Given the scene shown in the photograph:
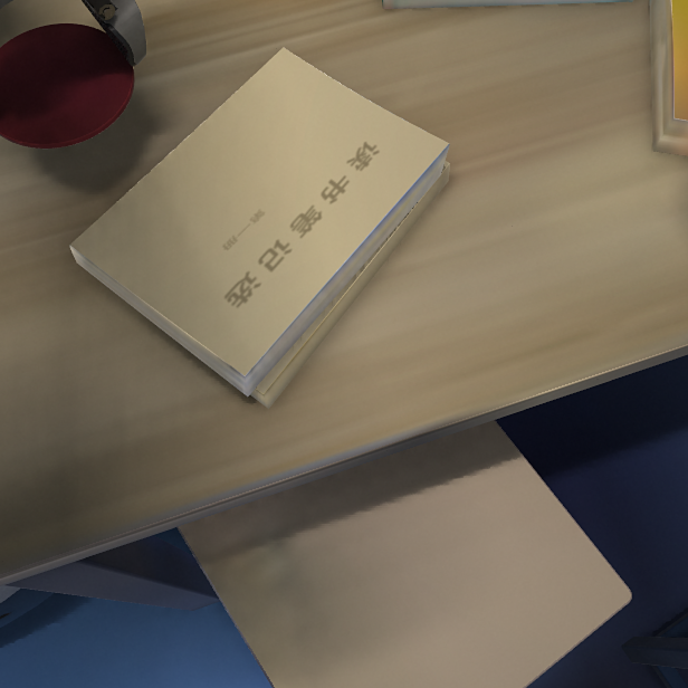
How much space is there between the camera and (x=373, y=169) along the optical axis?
1.366 ft

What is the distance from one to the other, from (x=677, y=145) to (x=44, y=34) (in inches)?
15.59

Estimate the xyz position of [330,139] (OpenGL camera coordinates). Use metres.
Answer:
(-0.008, 0.121, -0.429)

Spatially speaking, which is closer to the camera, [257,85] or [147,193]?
[147,193]

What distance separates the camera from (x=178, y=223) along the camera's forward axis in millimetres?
409

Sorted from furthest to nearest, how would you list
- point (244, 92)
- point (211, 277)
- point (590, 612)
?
1. point (590, 612)
2. point (244, 92)
3. point (211, 277)

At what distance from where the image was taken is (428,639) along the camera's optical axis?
62.8 cm

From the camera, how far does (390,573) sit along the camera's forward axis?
64.7cm

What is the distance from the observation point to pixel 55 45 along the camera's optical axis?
426mm

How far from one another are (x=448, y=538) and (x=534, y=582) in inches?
3.26

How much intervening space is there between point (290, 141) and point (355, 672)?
0.44 meters

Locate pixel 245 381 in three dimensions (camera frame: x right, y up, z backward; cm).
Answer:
(-5.0, -1.9, -37.0)

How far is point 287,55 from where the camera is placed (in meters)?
0.46

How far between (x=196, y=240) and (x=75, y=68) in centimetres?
12.6

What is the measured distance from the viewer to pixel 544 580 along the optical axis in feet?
2.12

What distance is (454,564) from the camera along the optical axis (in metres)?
0.65
